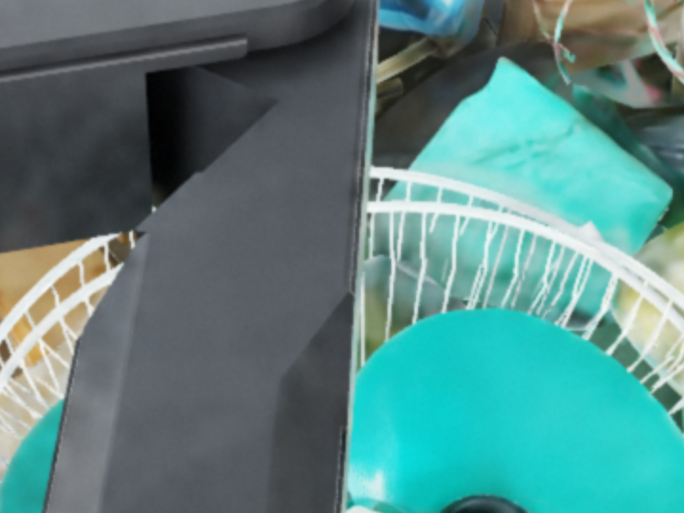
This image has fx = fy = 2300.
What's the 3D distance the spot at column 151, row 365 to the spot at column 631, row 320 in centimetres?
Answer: distance from the spot at column 151, row 365 to the spot at column 631, row 320 is roughly 56.1 cm
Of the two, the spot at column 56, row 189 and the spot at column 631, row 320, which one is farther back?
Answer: Looking at the spot at column 56, row 189 and the spot at column 631, row 320, the one further back is the spot at column 631, row 320.
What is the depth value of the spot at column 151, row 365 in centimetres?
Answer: The distance between the lens and the spot at column 151, row 365 is 72.4 cm.
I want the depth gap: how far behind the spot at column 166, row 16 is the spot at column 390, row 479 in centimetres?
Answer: With the spot at column 166, row 16 set to zero depth, the spot at column 390, row 479 sits at 32.4 cm.
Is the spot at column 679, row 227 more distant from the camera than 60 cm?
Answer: yes
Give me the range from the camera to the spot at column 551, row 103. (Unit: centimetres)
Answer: In this image, the depth of the spot at column 551, row 103 is roughly 130.5 cm.
